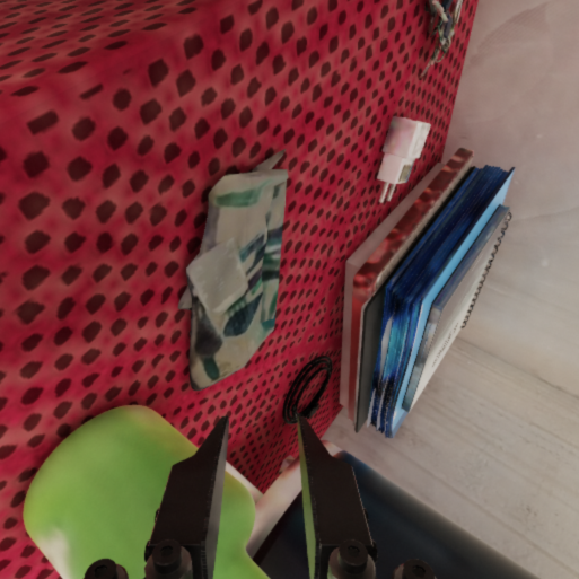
Point (x=37, y=236) and the book @ (x=406, y=215): how much farther off is the second one (centimetres)? Digits only.
Answer: 27.7
Is the distance from the camera to the blue folder @ (x=498, y=200) greater than the distance to point (x=182, y=130)? Write 1 for yes and 0 for no.
Answer: 1
Compute the depth of point (x=193, y=403) in camera coordinates. (Unit: centimetres) Digits only.
Answer: 28.3
Given point (x=175, y=503) and the grey spiral notebook @ (x=453, y=287), return the one farther from the camera.
Answer: grey spiral notebook @ (x=453, y=287)
In this photo, does point (x=488, y=446) lie less than 30 cm from the point the shot was taken from? Write 1 for yes and 0 for no.
Answer: 0
